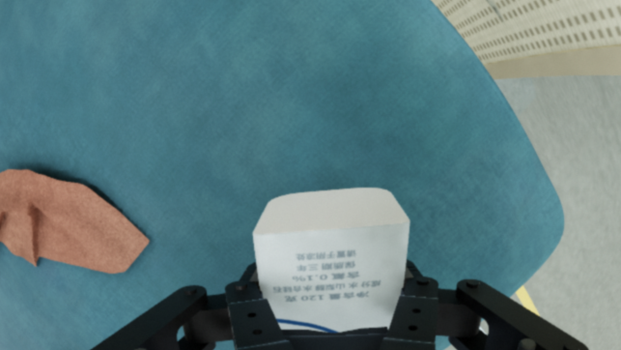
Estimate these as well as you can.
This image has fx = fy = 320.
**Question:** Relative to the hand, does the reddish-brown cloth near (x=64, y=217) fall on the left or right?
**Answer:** Left, I think.

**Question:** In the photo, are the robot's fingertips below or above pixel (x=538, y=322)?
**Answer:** In the photo, the robot's fingertips are above pixel (x=538, y=322).

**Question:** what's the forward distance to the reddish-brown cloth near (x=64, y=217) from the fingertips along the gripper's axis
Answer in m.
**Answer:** Approximately 0.078 m.

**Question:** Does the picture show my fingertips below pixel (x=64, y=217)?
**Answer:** Yes.

